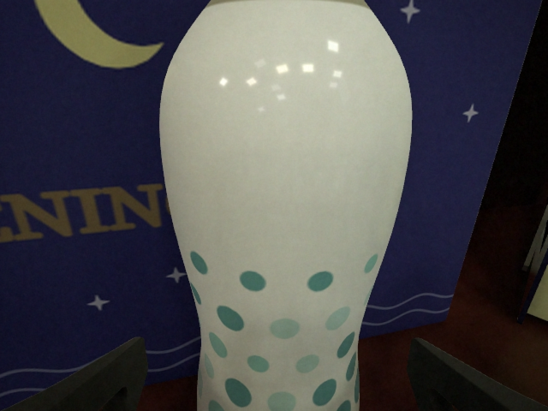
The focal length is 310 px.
- closer to camera (the spot at pixel (201, 205) vs the spot at pixel (125, 169)): the spot at pixel (201, 205)
- depth at the spot at pixel (355, 346): 10.7 cm
- farther-by the spot at pixel (87, 322) vs the spot at pixel (193, 50): 7.8 cm
- est. distance the spot at pixel (449, 347) to the spot at pixel (201, 205): 19.8 cm
- d(the spot at pixel (355, 346), the spot at pixel (125, 169)): 10.7 cm
- the spot at pixel (307, 229) range from camera: 6.7 cm
- the spot at pixel (449, 347) depth (from camera): 19.6 cm
- direct distance the spot at pixel (307, 229)–the spot at pixel (87, 322): 13.0 cm
